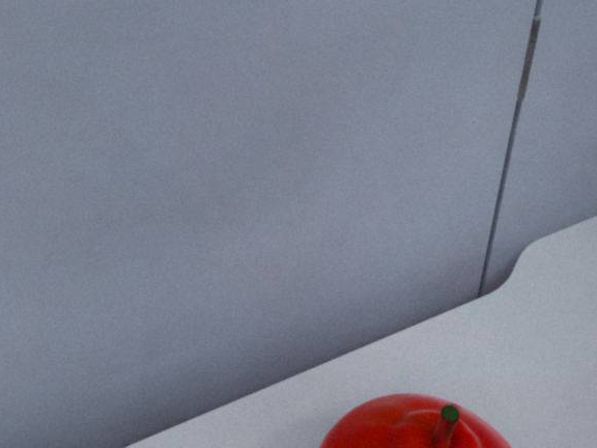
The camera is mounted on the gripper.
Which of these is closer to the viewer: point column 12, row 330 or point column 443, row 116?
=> point column 12, row 330
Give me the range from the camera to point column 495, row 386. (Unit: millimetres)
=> 319
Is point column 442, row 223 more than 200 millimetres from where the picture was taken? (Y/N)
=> Y
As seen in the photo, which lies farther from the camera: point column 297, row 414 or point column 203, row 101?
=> point column 297, row 414
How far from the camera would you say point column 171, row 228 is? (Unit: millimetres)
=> 267
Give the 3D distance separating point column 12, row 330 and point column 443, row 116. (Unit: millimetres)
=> 232
